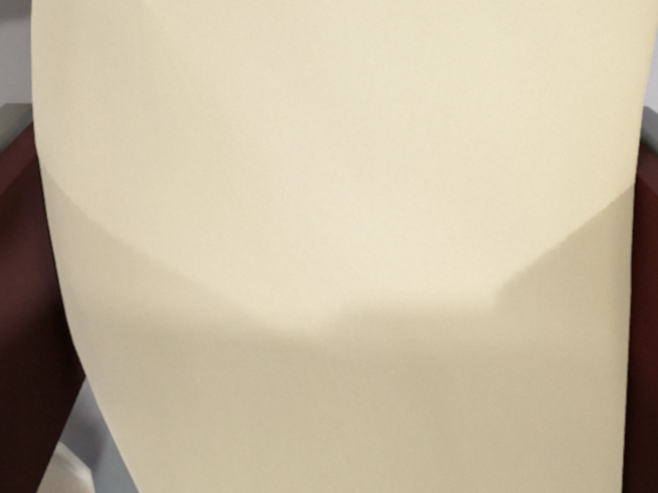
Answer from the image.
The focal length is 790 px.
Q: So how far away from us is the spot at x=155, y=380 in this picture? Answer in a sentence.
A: The picture puts the spot at x=155, y=380 at a depth of 6.0 centimeters.
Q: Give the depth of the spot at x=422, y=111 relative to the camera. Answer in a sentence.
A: The spot at x=422, y=111 is at a depth of 5.2 centimeters.
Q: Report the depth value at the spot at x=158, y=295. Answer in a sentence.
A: The distance between the lens and the spot at x=158, y=295 is 5.6 centimeters.
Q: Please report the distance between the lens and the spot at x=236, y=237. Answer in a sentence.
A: The z-distance from the camera to the spot at x=236, y=237 is 5.2 centimeters.
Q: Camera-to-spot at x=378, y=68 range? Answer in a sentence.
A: The camera is separated from the spot at x=378, y=68 by 5.0 centimeters.
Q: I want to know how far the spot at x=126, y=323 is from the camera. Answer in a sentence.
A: The picture puts the spot at x=126, y=323 at a depth of 5.9 centimeters.
